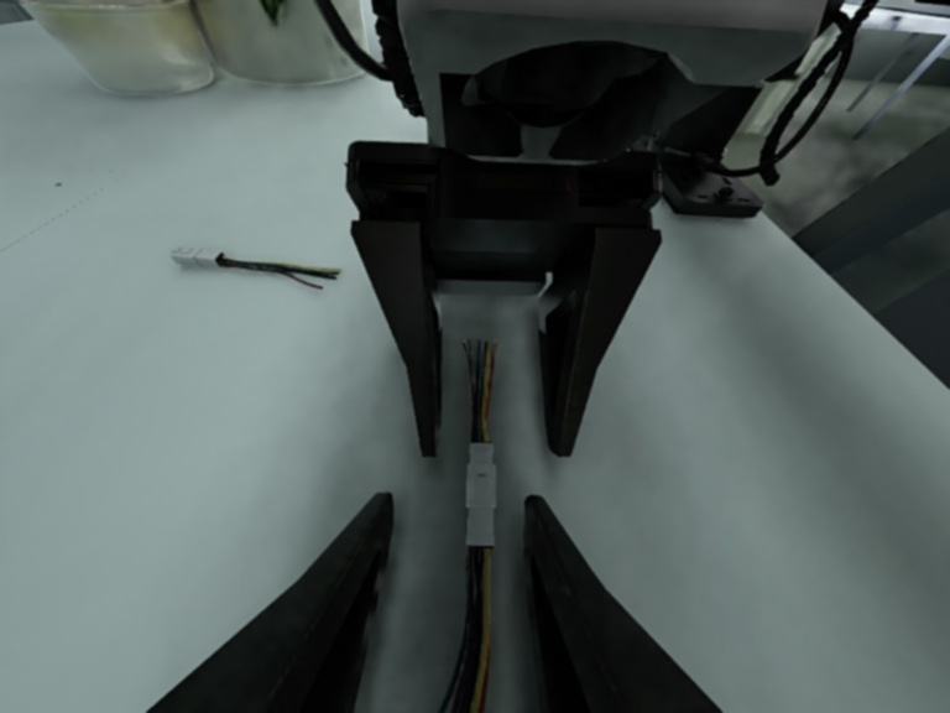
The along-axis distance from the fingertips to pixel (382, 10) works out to 1.0 in.
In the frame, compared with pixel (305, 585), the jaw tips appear higher.
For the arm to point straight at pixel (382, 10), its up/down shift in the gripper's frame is 4.9 in up.
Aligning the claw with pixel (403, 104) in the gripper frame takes 0.6 in left and 4.6 in up.
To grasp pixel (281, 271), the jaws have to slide left.
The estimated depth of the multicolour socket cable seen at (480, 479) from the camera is 4.2 in.
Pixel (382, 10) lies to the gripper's left.
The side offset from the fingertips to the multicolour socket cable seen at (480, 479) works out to 0.3 in right.
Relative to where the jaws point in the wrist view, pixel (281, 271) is 2.1 in up.
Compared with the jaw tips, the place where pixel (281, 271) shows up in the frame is higher.
